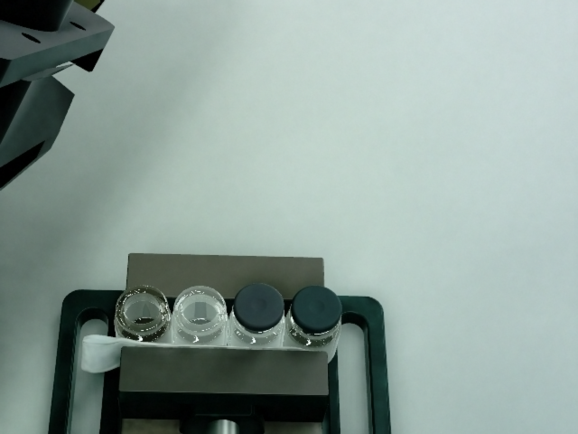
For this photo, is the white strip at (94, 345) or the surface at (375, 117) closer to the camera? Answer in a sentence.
Comparing the white strip at (94, 345) and the surface at (375, 117), the smaller distance from the camera belongs to the white strip at (94, 345).
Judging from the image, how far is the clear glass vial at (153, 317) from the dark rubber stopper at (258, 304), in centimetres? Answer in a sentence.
In the real scene, the clear glass vial at (153, 317) and the dark rubber stopper at (258, 304) are separated by 5.1 cm, point to point.
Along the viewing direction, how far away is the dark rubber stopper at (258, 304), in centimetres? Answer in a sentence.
Along the camera's viewing axis, the dark rubber stopper at (258, 304) is 41.2 cm out.
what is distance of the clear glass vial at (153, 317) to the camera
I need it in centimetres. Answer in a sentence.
The clear glass vial at (153, 317) appears at a camera distance of 44.0 cm.
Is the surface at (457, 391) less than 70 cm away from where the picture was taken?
Yes.
